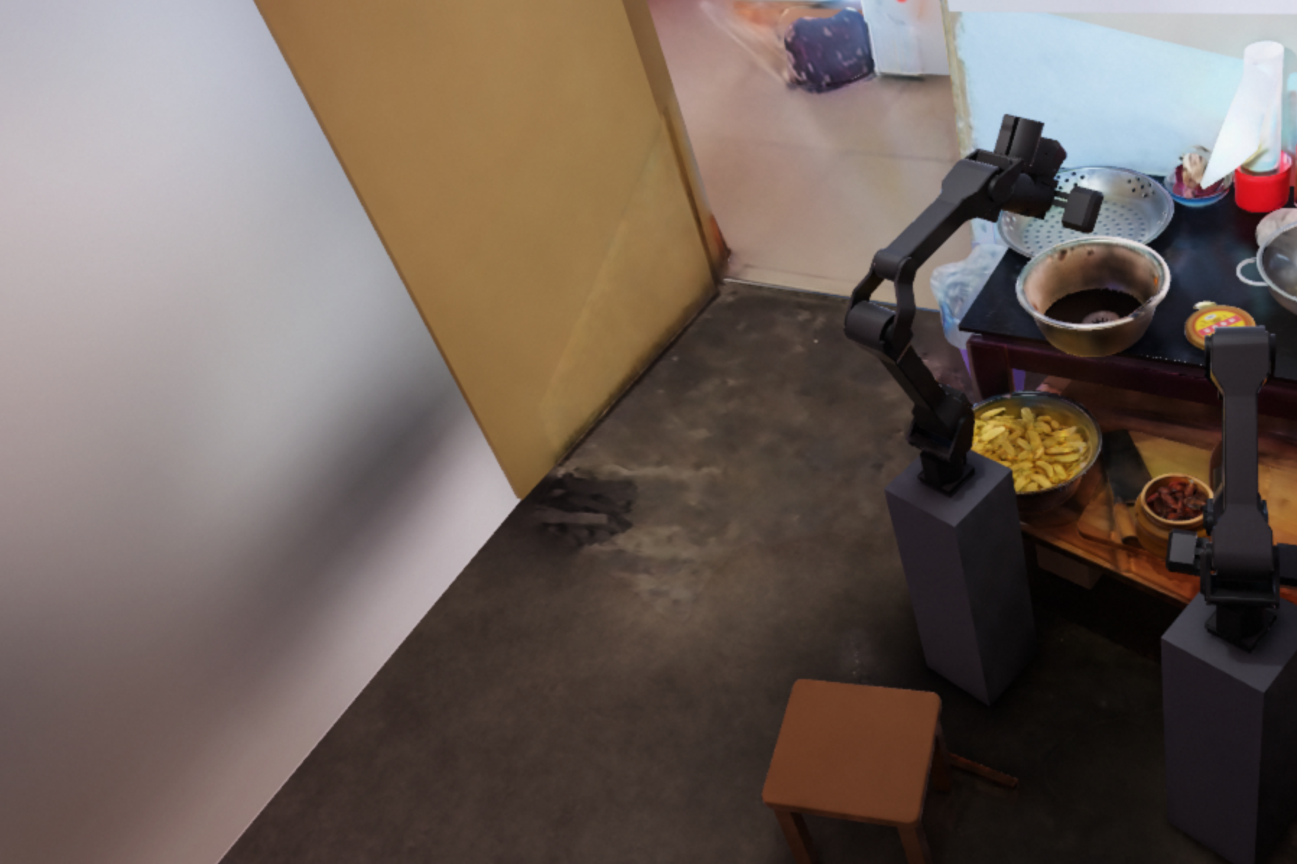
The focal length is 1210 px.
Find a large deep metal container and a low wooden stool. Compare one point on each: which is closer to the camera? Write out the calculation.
Large deep metal container: at (1115, 268), depth ~ 206.0 cm
Low wooden stool: at (839, 740), depth ~ 184.1 cm
Depths: 184.1 < 206.0
Closer to the camera: low wooden stool
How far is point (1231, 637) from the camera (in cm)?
151.9
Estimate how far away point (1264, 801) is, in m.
1.656
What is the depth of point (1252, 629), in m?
1.504
